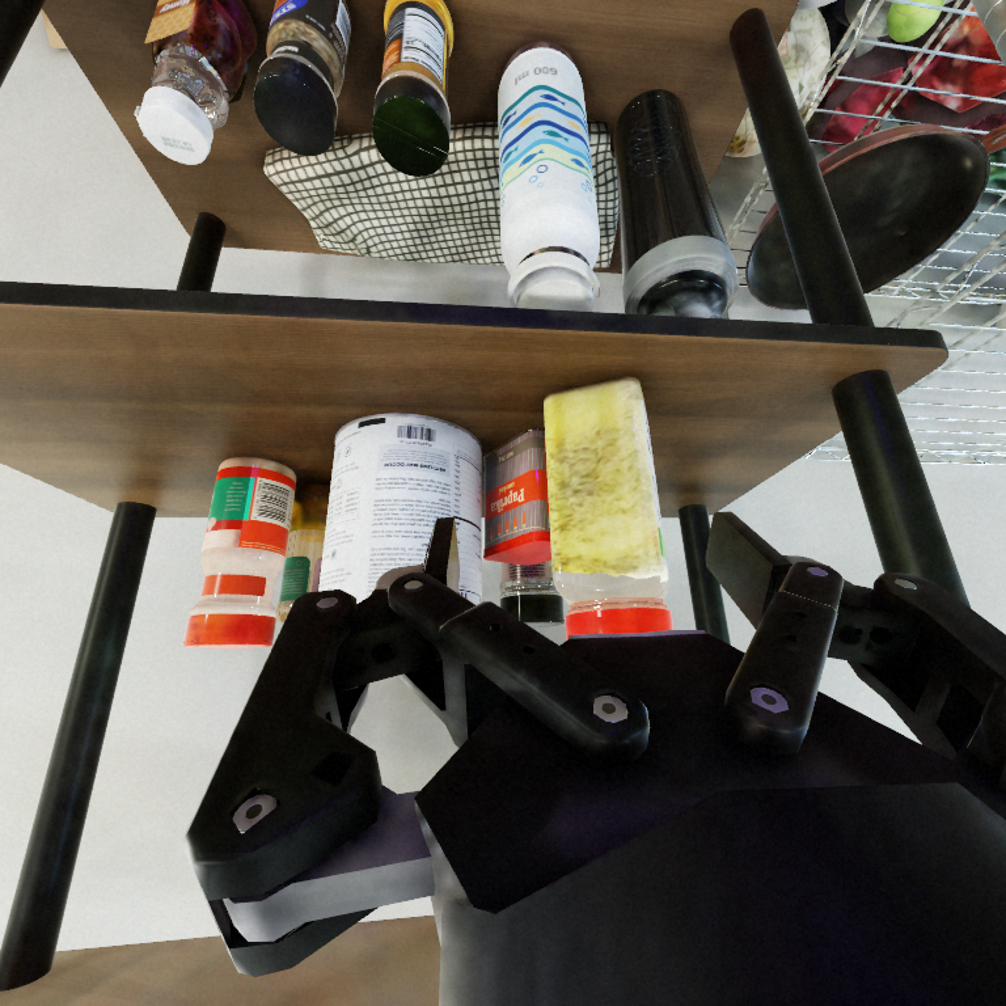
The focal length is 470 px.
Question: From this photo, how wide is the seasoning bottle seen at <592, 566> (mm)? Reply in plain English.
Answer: The width across the seasoning bottle seen at <592, 566> works out to 56 mm.

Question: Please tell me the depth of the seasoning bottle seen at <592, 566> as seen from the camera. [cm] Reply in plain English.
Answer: Along the camera's viewing axis, the seasoning bottle seen at <592, 566> is 23.1 cm out.

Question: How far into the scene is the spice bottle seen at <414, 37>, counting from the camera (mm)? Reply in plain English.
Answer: The camera sees the spice bottle seen at <414, 37> at a depth of 340 mm.

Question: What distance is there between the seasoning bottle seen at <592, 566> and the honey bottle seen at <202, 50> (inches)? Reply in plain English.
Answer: Measured in 3D, the distance from the seasoning bottle seen at <592, 566> to the honey bottle seen at <202, 50> is 17.8 in.

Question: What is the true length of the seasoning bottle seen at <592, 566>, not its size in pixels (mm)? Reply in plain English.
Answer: Taking its longest dimension, the seasoning bottle seen at <592, 566> measures about 123 mm.

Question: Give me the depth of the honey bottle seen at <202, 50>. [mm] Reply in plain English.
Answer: The honey bottle seen at <202, 50> appears at a camera distance of 332 mm.

